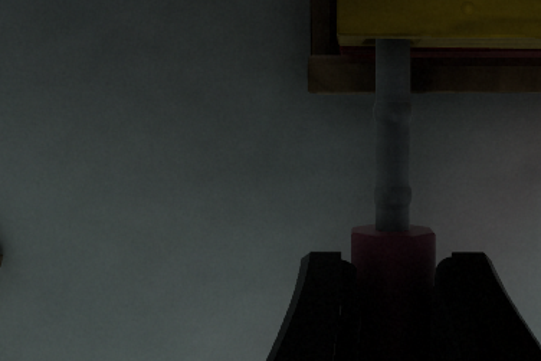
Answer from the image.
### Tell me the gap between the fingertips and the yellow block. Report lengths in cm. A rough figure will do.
I'd put it at 4cm.

